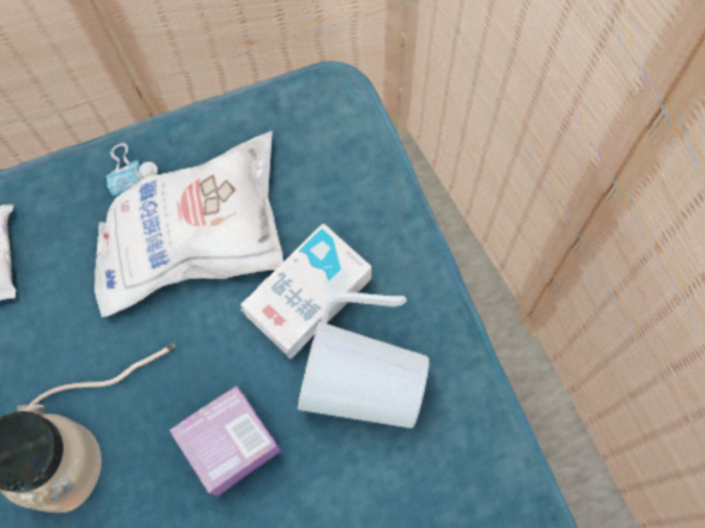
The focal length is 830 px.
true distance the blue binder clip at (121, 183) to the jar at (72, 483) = 30.2 centimetres
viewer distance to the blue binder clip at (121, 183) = 84.3 centimetres
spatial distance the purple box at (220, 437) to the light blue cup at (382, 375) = 15.2 centimetres
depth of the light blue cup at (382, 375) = 71.1 centimetres
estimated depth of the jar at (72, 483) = 70.5 centimetres
